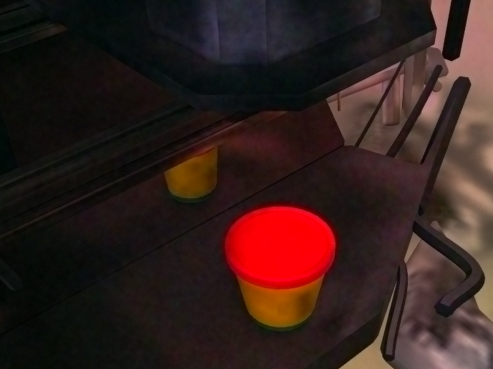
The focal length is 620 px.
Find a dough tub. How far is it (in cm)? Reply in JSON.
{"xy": [286, 261], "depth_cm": 38.0}
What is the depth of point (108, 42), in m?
0.315
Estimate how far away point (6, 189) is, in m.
0.245
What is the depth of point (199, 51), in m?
0.292
